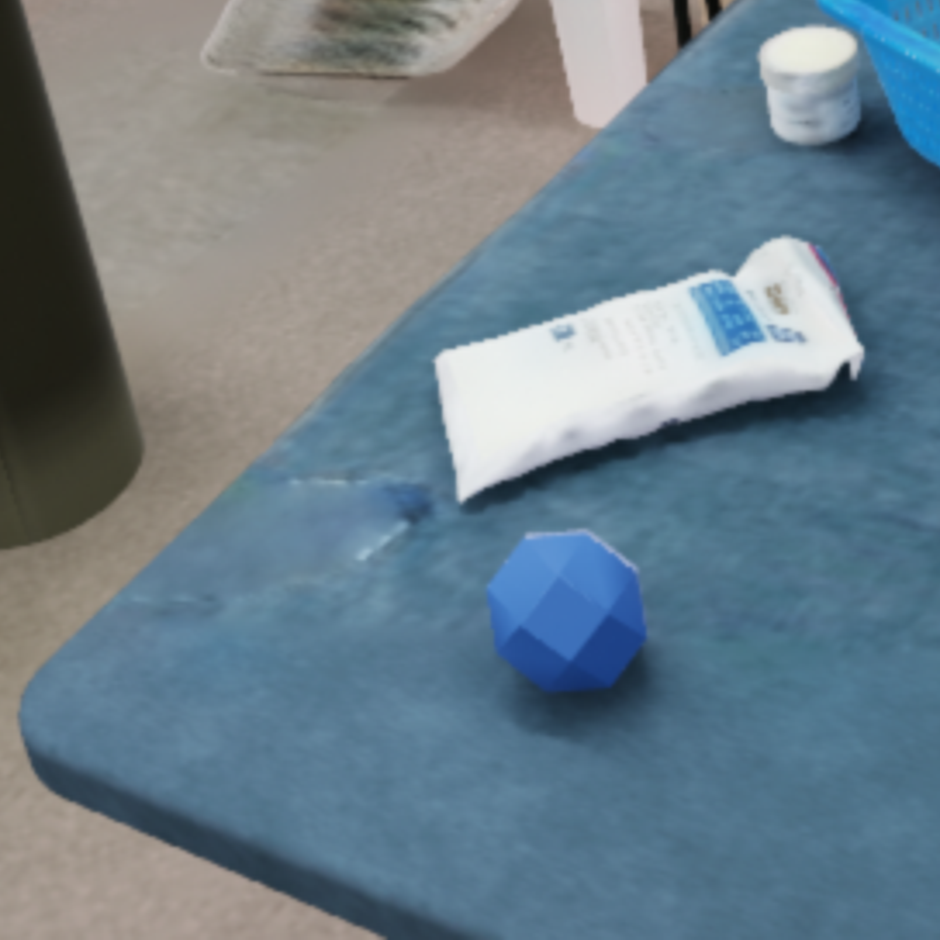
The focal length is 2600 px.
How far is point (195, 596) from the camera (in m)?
1.211
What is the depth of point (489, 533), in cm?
120.6
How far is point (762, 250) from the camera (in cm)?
131.8
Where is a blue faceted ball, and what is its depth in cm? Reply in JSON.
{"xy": [589, 623], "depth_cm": 106.6}
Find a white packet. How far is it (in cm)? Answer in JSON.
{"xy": [796, 347], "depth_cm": 123.8}
